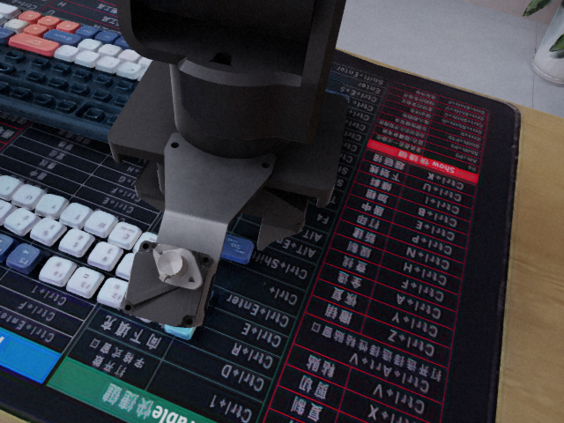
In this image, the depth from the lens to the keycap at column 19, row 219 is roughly 304mm.
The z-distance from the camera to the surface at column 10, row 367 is 259mm.
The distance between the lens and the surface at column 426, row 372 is 280mm.
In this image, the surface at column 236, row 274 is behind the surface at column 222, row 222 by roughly 129mm.
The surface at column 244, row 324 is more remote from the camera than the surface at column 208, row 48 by 121mm.
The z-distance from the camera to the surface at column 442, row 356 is 288mm.
